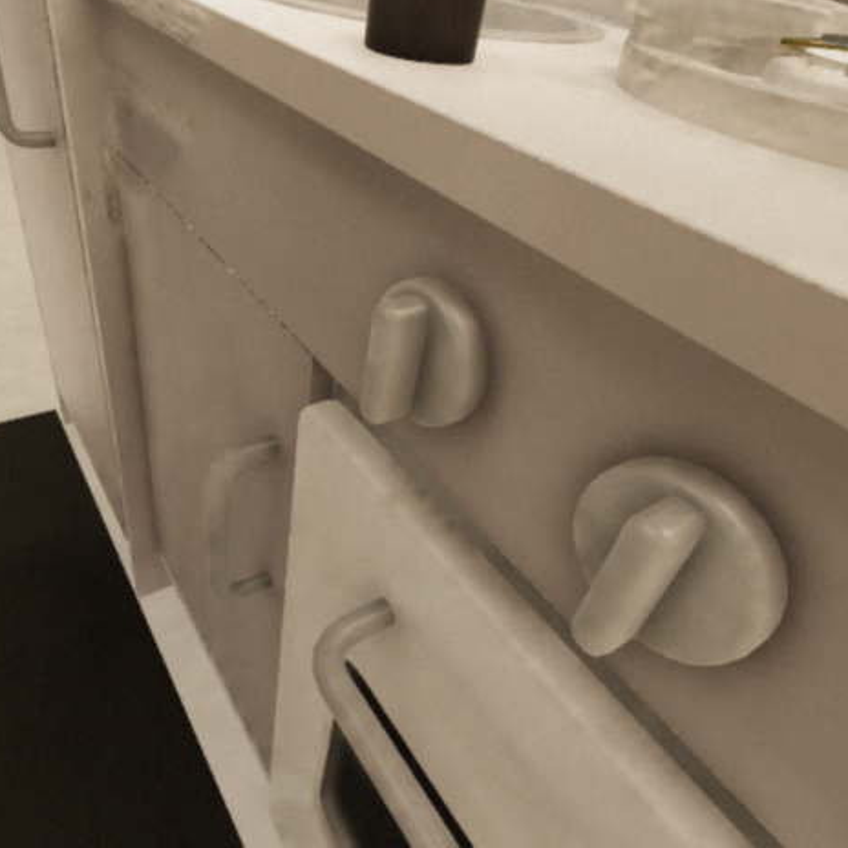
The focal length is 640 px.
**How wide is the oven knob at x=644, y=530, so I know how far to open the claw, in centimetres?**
~3.5 centimetres

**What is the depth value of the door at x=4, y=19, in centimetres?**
~42.5 centimetres

